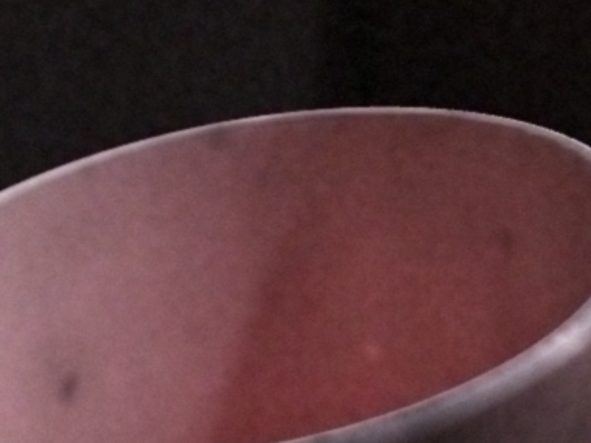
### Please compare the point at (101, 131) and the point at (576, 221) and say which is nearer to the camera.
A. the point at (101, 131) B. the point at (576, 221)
B. the point at (576, 221)

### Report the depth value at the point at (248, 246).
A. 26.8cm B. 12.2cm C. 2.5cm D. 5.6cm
B. 12.2cm

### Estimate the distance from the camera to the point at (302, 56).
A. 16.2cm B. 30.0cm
B. 30.0cm

